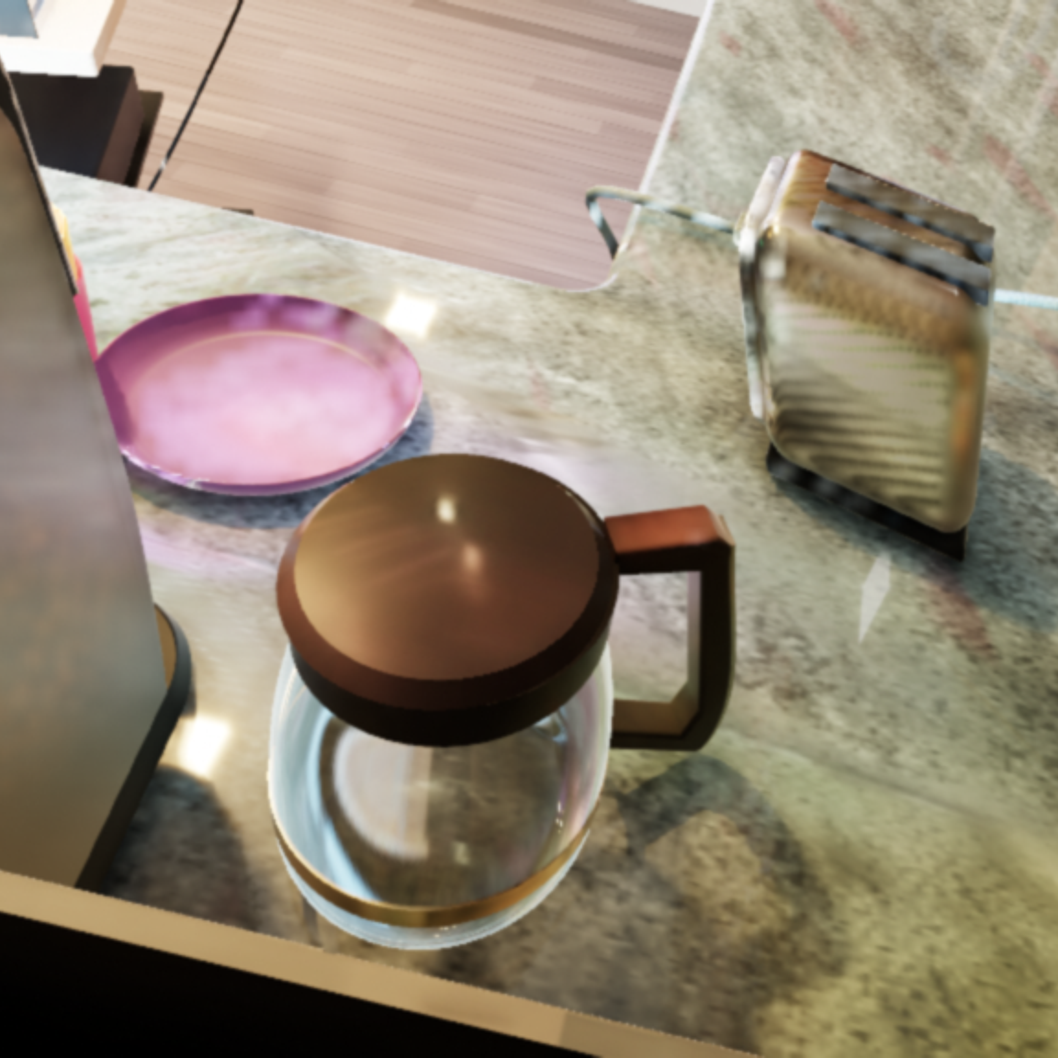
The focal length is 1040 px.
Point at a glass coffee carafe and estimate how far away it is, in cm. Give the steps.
Position in the image: (362, 844)
Edges: (284, 863), (736, 545)
Apparent span = sqrt((736 - 284)^2 + (863 - 545)^2) = 553 px
Actual span: about 23.4 cm
Depth = focal length * actual span / apparent span = 1040 * 23.4 / 553 = 44.0 cm
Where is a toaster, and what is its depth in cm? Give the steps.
Position in the image: (836, 406)
Edges: (842, 506), (872, 174)
Apparent span = sqrt((872 - 842)^2 + (506 - 174)^2) = 333 px
Actual span: about 21.2 cm
Depth = focal length * actual span / apparent span = 1040 * 21.2 / 333 = 66.2 cm
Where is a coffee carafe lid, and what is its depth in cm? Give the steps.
Position in the image: (392, 616)
Edges: (277, 582), (613, 582)
Apparent span = 613 - 277 = 336 px
Actual span: about 12.5 cm
Depth = focal length * actual span / apparent span = 1040 * 12.5 / 336 = 38.7 cm
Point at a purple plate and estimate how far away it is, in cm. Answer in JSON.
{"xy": [190, 393], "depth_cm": 68.9}
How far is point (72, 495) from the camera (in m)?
0.39
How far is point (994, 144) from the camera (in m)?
1.12
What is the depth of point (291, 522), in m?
0.63
